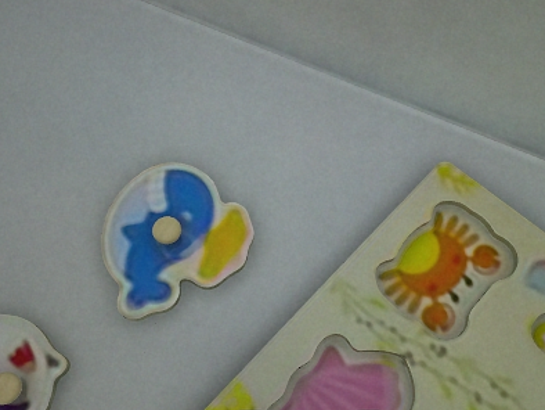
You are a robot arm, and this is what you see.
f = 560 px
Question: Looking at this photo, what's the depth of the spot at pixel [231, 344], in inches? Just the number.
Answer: 9.4

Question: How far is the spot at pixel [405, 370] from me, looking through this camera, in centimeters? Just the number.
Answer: 23.1

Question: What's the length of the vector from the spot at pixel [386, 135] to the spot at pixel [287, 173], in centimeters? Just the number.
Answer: 5.5

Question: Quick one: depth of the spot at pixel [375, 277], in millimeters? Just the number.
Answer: 247

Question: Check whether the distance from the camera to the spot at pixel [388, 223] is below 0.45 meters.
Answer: Yes

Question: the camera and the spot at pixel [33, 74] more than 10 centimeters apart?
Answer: Yes

